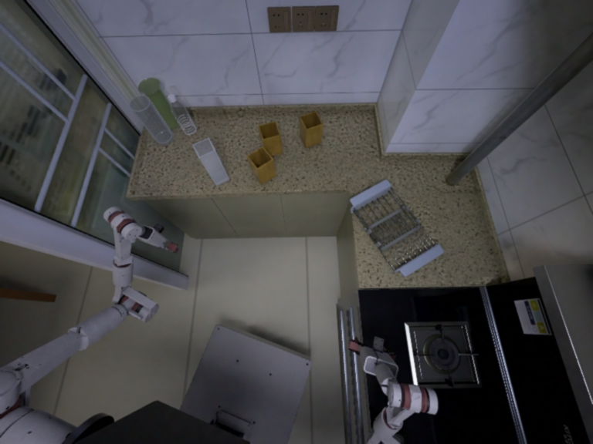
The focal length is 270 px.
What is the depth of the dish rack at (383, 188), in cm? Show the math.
True size ~ 38.3 cm
Opposite edges: (367, 189), (422, 266)
Apparent size = sqrt((422 - 367)**2 + (266 - 189)**2) = 95 px
Depth = focal length * true size / apparent size = 270 * 38.3 / 95 = 108.9 cm
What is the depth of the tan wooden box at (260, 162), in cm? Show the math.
True size ~ 14.8 cm
Opposite edges: (254, 151), (270, 178)
Apparent size = sqrt((270 - 254)**2 + (178 - 151)**2) = 31 px
Depth = focal length * true size / apparent size = 270 * 14.8 / 31 = 128.9 cm
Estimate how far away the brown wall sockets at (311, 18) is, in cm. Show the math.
True size ~ 26.0 cm
Opposite edges: (268, 19), (338, 18)
Apparent size = sqrt((338 - 268)**2 + (19 - 18)**2) = 70 px
Depth = focal length * true size / apparent size = 270 * 26.0 / 70 = 100.3 cm
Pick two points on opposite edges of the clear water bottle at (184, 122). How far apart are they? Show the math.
True size ~ 18.4 cm
Opposite edges: (174, 102), (191, 134)
Apparent size = sqrt((191 - 174)**2 + (134 - 102)**2) = 36 px
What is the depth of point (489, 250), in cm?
114.7
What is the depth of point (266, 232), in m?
1.877
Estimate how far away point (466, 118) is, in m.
1.071
